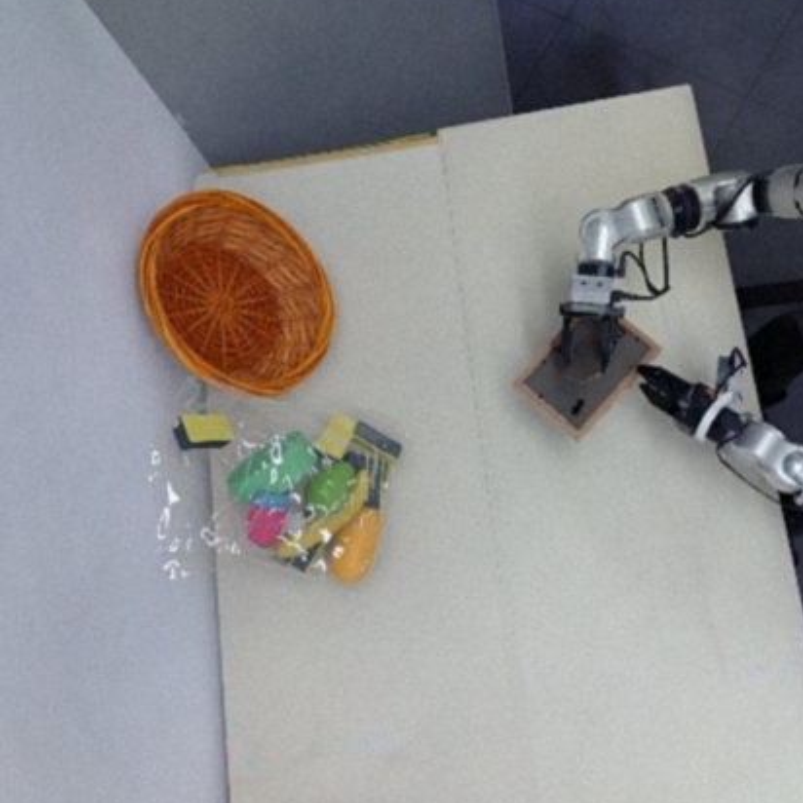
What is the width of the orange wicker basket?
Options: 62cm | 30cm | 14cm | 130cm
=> 30cm
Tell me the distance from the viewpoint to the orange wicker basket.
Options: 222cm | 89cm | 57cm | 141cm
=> 141cm
